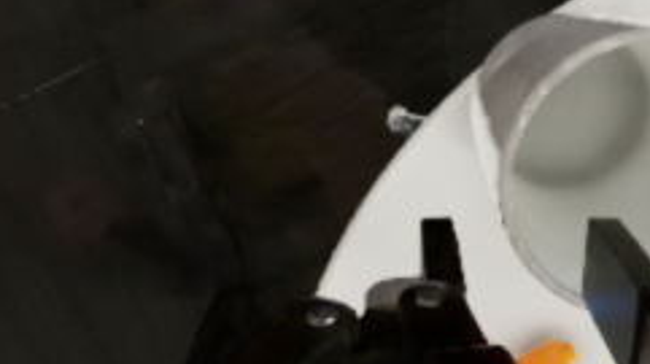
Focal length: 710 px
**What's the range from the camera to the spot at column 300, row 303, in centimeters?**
Approx. 12.3 centimetres

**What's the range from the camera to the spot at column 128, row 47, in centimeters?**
Approx. 108.7 centimetres

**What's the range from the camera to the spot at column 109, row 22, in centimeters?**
Approx. 107.9 centimetres

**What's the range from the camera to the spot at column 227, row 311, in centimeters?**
Approx. 100.4 centimetres

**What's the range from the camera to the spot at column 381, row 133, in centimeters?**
Approx. 109.2 centimetres

